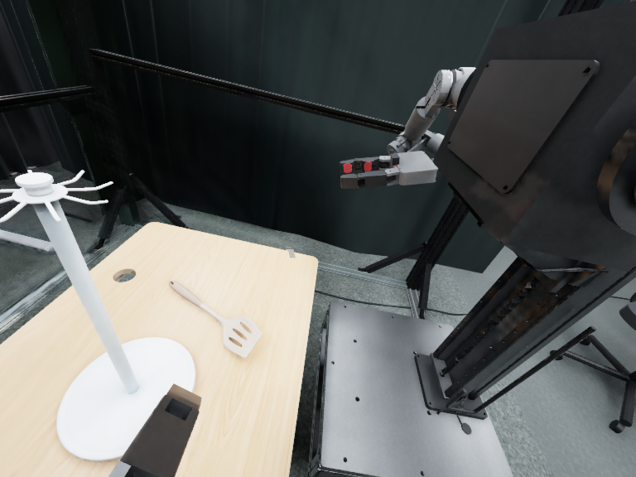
| measured distance the beige slotted spatula seen at (248, 347) to the white utensil stand seen at (132, 392) (cm) | 21.2 |
| measured distance the point at (488, 421) to the point at (566, 212) (cm) | 78.3 |
| measured distance the point at (214, 217) to the point at (410, 367) (cm) | 171.2 |
